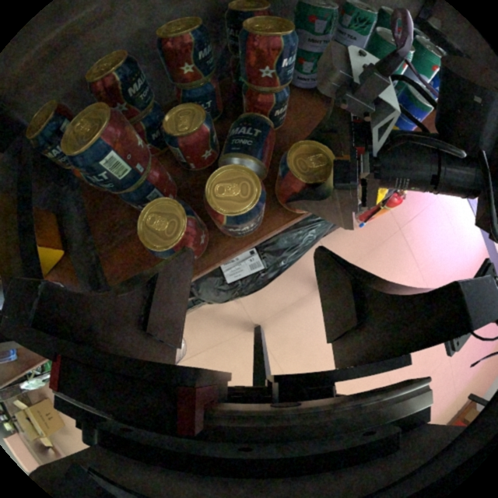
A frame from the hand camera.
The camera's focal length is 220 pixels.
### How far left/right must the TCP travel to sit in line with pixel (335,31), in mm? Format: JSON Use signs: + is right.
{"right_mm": 153}

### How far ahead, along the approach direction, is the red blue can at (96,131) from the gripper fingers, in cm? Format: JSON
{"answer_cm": 6.7}

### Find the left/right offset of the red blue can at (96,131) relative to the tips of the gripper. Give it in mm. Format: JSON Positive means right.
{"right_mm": -124}

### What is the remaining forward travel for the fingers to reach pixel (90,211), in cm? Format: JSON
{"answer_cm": 13.8}

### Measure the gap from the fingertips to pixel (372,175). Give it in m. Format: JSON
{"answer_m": 0.098}

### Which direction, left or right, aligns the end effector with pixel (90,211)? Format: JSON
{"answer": "left"}

